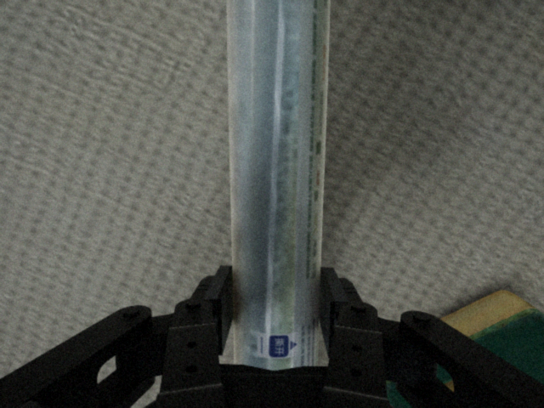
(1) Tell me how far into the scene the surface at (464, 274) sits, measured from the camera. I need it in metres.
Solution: 0.227 m
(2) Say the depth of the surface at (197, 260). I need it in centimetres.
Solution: 22.9 cm
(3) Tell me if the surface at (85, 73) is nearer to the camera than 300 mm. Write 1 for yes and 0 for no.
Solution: 1
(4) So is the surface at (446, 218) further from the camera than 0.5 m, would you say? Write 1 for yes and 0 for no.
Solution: 0
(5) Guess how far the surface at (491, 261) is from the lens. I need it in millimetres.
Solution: 224 mm
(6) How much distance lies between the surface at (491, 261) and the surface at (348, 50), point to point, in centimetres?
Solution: 17.0 cm
